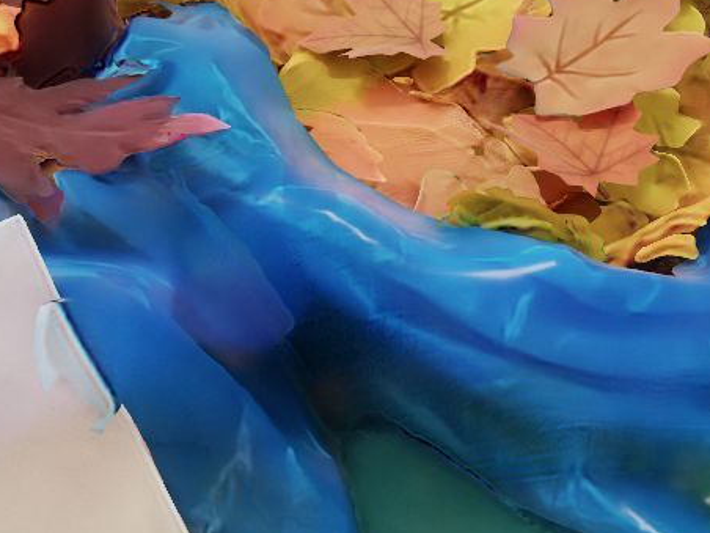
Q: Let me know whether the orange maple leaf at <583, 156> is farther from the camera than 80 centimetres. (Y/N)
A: N
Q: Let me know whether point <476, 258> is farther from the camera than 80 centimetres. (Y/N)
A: N
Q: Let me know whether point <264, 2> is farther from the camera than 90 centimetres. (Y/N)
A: N
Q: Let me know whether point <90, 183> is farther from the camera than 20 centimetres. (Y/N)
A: Y
